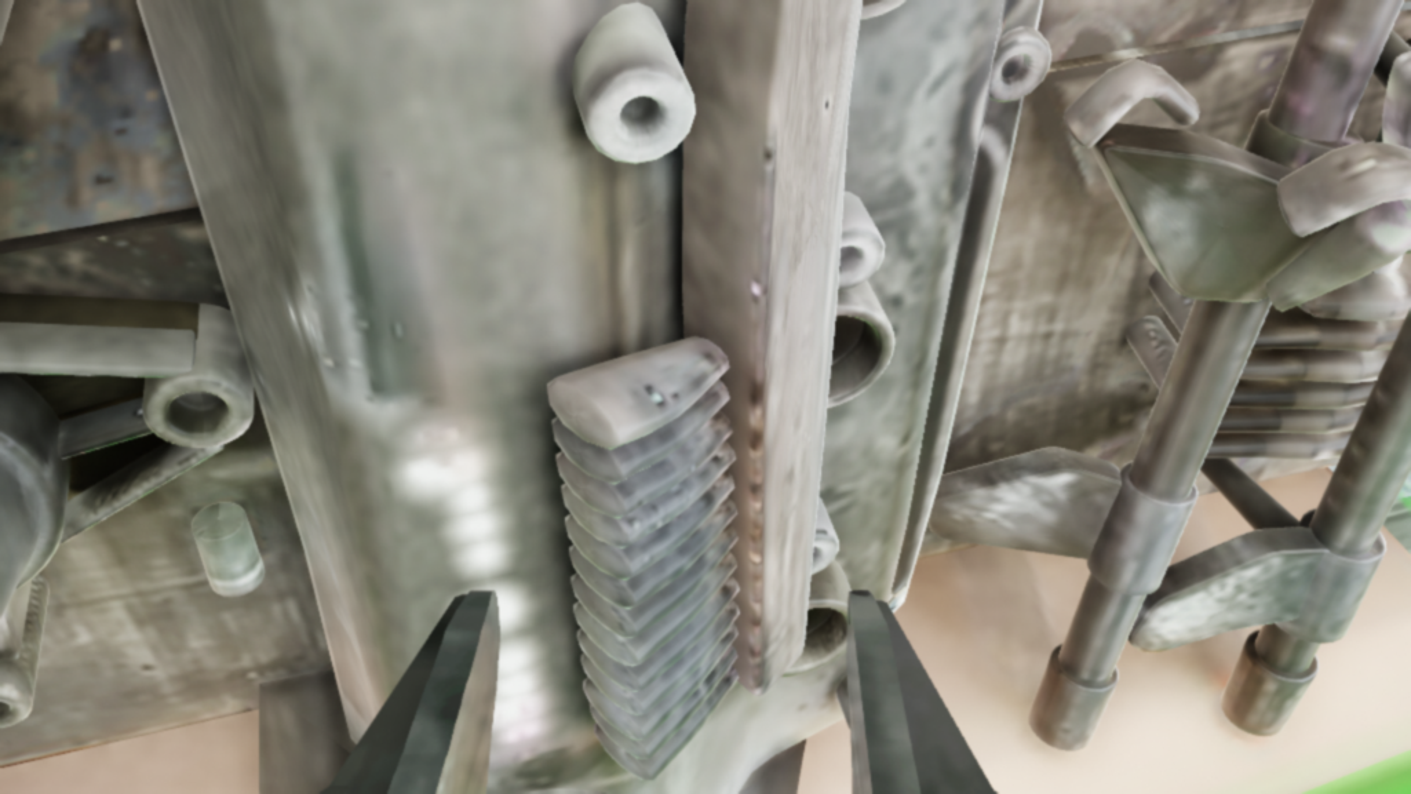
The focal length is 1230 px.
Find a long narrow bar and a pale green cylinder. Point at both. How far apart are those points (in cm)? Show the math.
Long narrow bar: at (725, 411), depth ≈ 18.8 cm
Pale green cylinder: at (222, 545), depth ≈ 25.6 cm
Gap in the image plane ≈ 10.7 cm
Depth gap = 25.6 - 18.8 = 6.8 cm
Straight-line distance = √(gap in the image plane² + depth gap²) = √(10.7² + 6.8²) = 12.7 cm
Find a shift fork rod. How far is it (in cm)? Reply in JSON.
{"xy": [1298, 182], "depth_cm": 19.3}
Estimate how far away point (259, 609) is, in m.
0.290
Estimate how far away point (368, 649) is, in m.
0.209
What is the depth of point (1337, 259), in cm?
21.1
